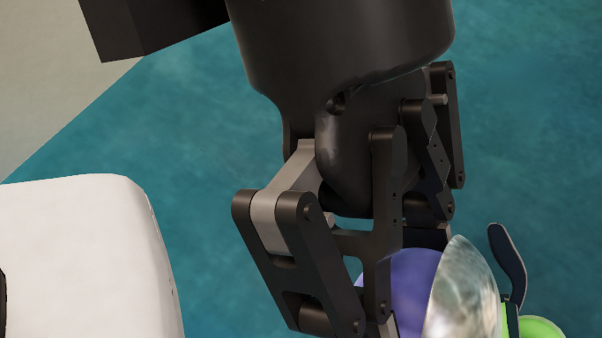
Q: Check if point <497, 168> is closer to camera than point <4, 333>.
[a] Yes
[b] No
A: b
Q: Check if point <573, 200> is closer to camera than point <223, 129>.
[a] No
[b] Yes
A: b
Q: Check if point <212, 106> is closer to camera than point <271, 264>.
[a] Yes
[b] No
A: b
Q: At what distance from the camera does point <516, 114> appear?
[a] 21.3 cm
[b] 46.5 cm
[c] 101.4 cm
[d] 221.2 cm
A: b
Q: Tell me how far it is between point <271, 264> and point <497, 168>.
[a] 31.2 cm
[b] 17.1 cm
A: a
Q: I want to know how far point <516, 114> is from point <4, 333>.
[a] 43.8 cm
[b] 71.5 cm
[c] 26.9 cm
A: a
